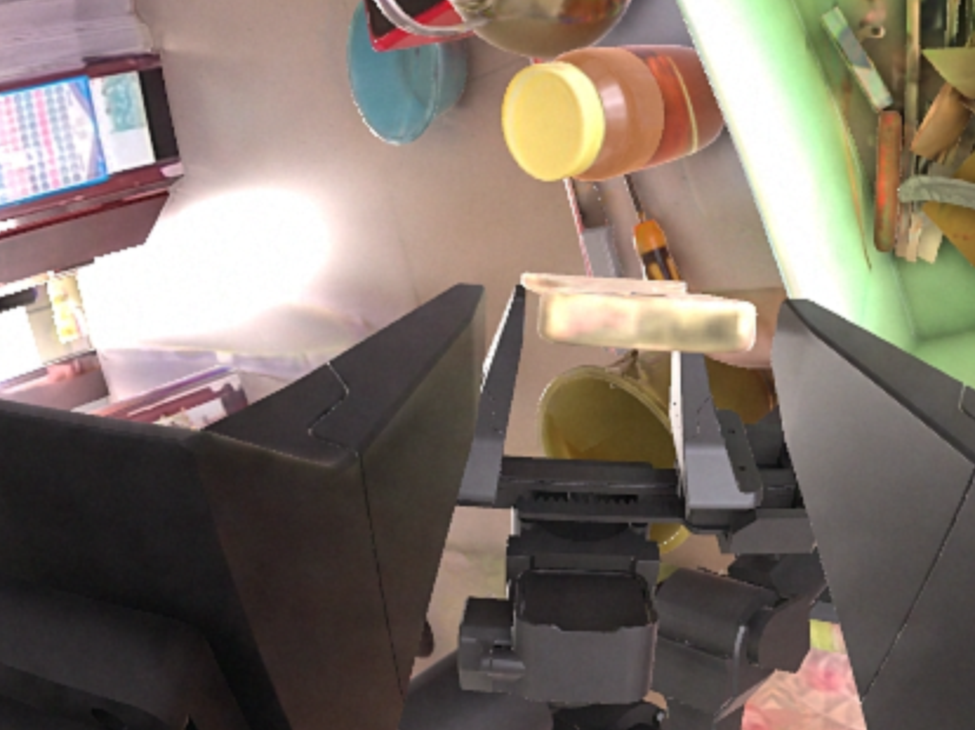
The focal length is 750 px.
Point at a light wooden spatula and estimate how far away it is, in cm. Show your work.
Position in the image: (606, 326)
Edges: (539, 308), (755, 320)
Size in pixels = sqrt((755 - 539)^2 + (320 - 308)^2) = 216 px
Physical size ≈ 2.4 cm
Distance from the camera = focal length * physical size / size in pixels = 750 * 2.4 / 216 = 8.3 cm
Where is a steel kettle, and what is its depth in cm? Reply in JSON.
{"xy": [549, 8], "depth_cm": 51.2}
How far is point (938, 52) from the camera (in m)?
0.371
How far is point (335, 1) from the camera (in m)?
1.682
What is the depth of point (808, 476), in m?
0.092
